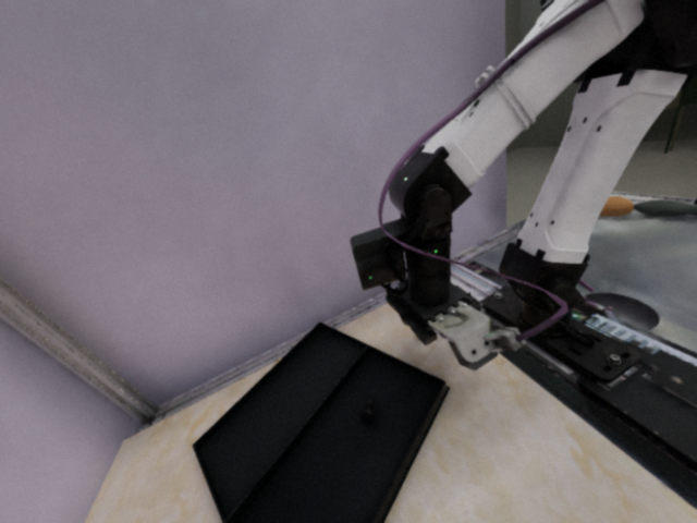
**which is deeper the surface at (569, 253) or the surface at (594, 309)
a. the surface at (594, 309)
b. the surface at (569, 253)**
a.

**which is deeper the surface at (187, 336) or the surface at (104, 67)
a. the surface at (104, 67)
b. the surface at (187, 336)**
b.

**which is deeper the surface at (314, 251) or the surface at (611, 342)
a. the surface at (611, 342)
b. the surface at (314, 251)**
b.

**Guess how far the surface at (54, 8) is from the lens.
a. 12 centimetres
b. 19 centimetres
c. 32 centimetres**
c.

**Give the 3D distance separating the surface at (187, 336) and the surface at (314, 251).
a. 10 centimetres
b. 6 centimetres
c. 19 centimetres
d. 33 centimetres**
d.

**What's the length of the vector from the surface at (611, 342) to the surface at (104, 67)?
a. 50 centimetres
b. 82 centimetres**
b.

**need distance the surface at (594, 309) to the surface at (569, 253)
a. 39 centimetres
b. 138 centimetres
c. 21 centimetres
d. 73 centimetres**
c.

